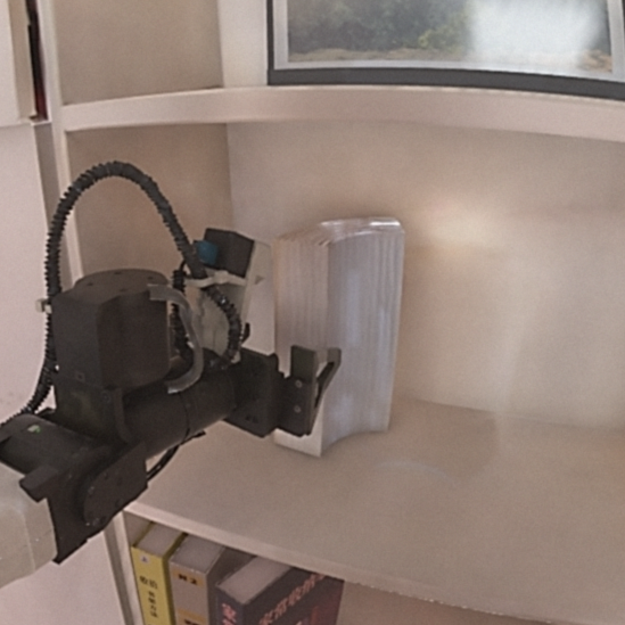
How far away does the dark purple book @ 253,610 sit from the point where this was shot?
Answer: 18.9 inches from the camera.
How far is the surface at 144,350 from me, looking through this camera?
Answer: The surface at 144,350 sits about 12.5 inches away.
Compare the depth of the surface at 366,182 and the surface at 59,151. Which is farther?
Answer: The more distant is the surface at 366,182.
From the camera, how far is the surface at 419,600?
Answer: 30.4 inches.
